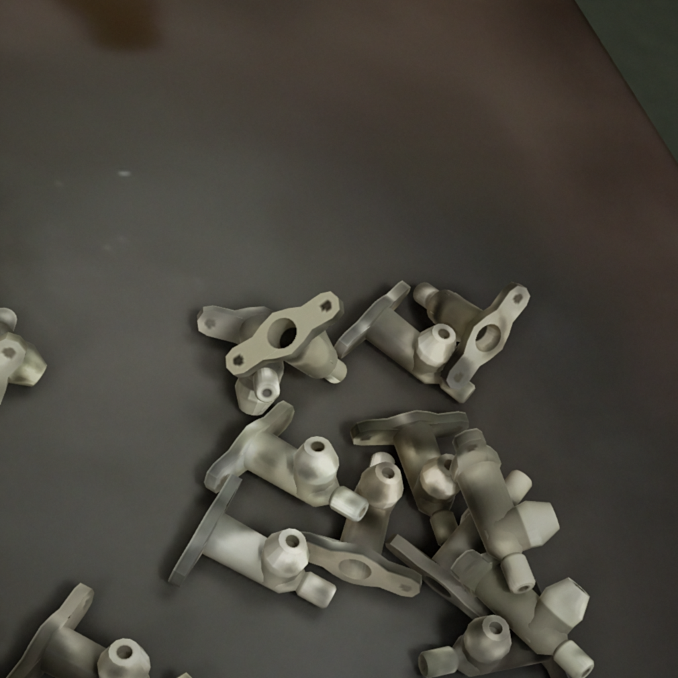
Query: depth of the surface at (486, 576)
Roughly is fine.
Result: 52 cm
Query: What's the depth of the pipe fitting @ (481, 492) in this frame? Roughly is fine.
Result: 52 cm
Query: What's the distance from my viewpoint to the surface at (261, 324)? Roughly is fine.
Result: 57 cm
